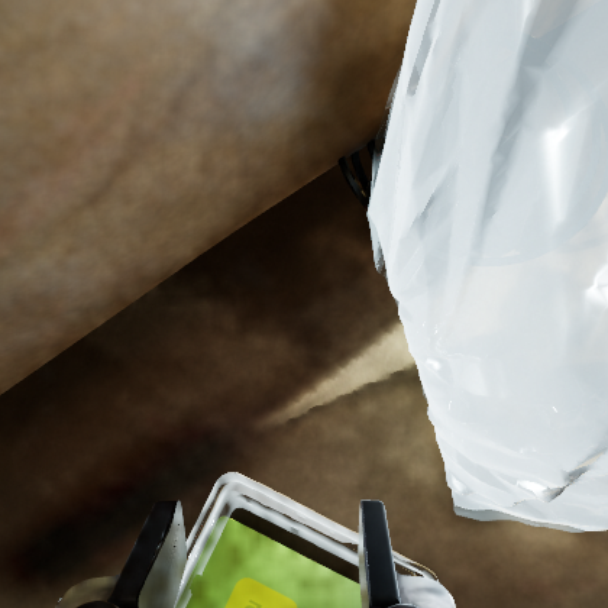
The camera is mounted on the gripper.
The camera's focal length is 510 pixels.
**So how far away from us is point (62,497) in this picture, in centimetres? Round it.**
21 centimetres

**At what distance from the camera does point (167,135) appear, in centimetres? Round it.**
13 centimetres

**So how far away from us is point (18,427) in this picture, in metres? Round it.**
0.22 metres

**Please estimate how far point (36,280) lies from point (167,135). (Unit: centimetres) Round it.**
5 centimetres

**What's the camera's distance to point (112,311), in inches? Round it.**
7 inches

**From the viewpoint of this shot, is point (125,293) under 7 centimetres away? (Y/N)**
N

